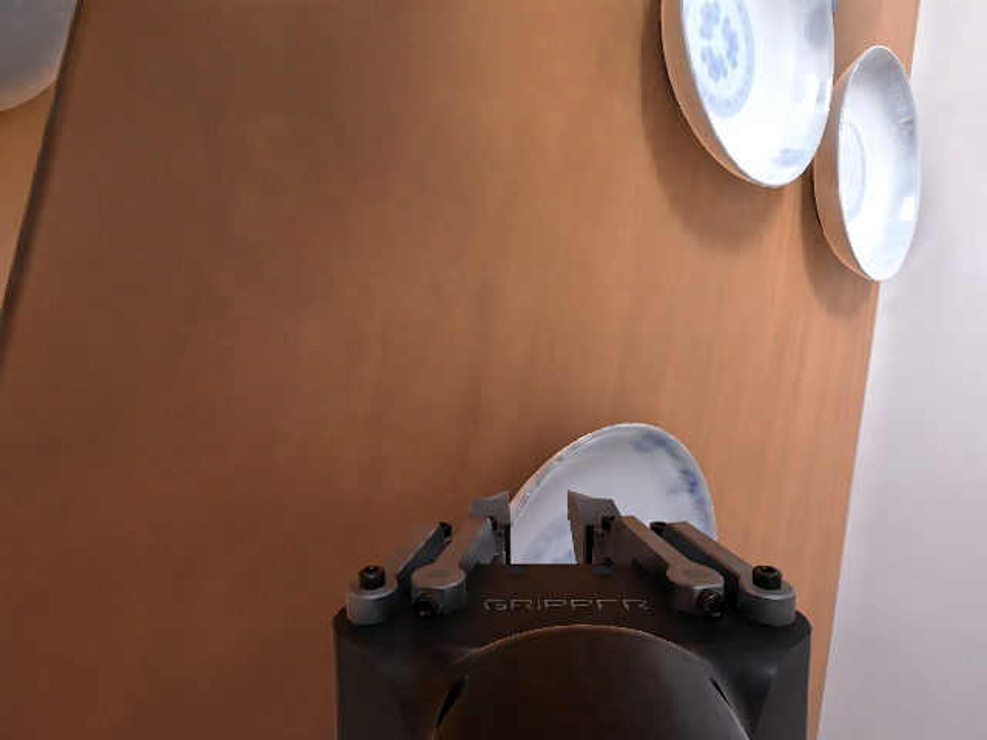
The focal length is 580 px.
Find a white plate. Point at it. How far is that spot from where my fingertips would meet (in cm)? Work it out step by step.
Where the fingertips would meet: at (536, 495), depth ~ 23.0 cm
White plate: at (859, 218), depth ~ 57.2 cm
Ahead = object depth - fingertip depth = 57.2 - 23.0 = 34.2 cm
Right of the fingertips ~ 34.5 cm
Down from the fingertips ~ -20.0 cm
Straight-line distance = sqrt(ahead**2 + right**2 + down**2) = sqrt(34.2**2 + 34.5**2 + (-20.0)**2) = 52.5 cm
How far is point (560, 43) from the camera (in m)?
0.32
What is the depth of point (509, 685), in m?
0.08
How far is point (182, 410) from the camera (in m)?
0.21
